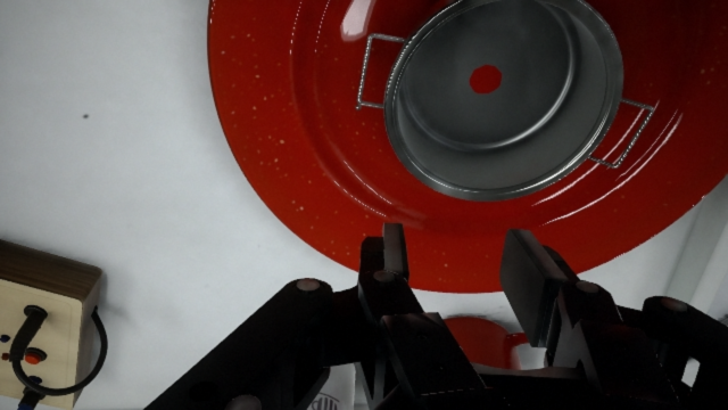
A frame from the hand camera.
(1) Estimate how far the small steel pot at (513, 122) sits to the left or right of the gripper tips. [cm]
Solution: From here, 4.6 centimeters to the right.
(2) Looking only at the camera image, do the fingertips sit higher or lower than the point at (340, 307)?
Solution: The fingertips are higher in the camera image.
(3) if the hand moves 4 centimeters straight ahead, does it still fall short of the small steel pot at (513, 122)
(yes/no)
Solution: yes
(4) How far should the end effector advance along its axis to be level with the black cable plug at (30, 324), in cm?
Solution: 10.6 centimeters or so.
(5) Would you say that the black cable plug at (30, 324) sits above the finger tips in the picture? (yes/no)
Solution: No.
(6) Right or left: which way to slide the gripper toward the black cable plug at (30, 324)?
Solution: Easy: left.
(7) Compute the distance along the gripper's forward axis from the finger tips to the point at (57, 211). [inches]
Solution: Estimated 5.0 inches.
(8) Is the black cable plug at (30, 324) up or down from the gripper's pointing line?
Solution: It's down.
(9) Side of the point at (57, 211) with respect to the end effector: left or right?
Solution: Confirmed: left.
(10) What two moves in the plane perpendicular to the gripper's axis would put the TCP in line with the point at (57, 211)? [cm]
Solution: It's 21.9 centimeters to the left and 3.5 centimeters down.
